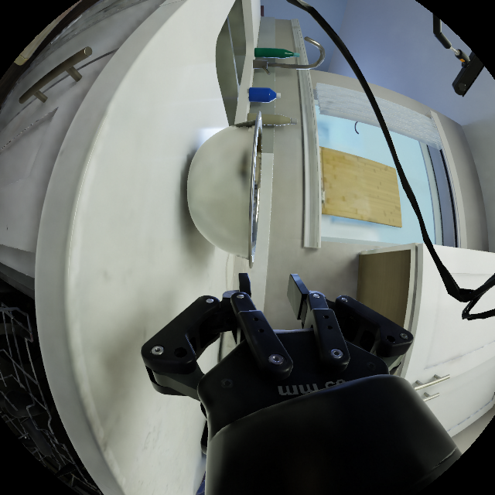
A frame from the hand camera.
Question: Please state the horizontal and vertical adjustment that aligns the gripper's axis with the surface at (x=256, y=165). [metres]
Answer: 0.009 m right, 0.116 m up

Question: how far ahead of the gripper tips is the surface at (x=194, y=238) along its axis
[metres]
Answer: Approx. 0.106 m

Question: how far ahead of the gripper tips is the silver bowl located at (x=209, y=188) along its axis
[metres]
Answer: Approx. 0.040 m

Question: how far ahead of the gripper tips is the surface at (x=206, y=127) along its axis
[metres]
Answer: Approx. 0.144 m

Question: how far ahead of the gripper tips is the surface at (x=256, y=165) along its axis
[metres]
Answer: Approx. 0.191 m

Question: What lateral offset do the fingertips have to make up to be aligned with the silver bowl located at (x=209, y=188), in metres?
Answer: 0.050 m left

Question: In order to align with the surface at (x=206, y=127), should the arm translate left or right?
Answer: Left

